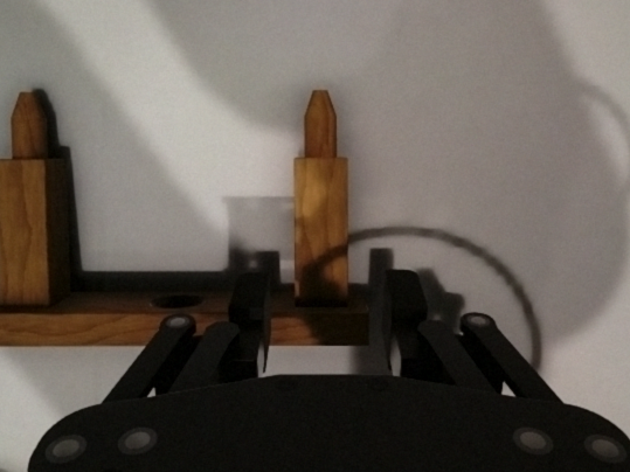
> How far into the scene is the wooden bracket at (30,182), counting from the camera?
18.0 centimetres
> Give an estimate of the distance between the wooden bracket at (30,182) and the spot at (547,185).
16.1 centimetres
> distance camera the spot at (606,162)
19.5 centimetres
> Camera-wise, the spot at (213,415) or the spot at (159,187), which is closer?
the spot at (213,415)
